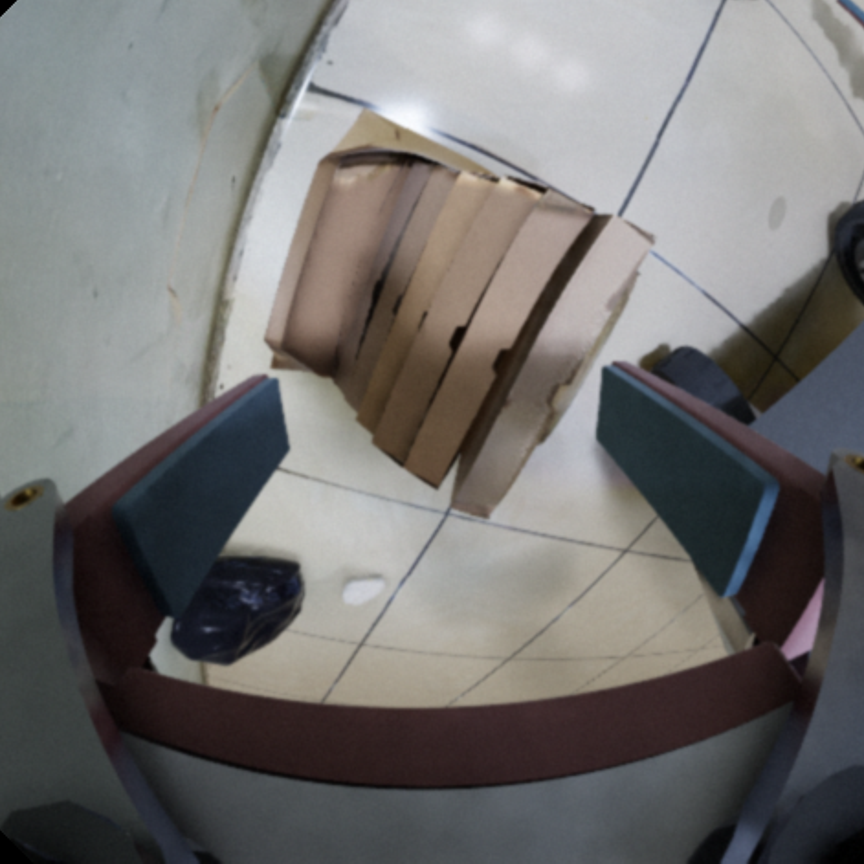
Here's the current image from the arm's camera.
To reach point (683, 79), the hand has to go right.
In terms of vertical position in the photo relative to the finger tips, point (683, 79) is further up.
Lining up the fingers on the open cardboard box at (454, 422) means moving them 0.009 meters right and 0.051 meters down.
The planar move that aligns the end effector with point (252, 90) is 0.125 meters left and 0.169 meters up.
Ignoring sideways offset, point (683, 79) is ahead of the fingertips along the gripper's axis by 0.264 meters.
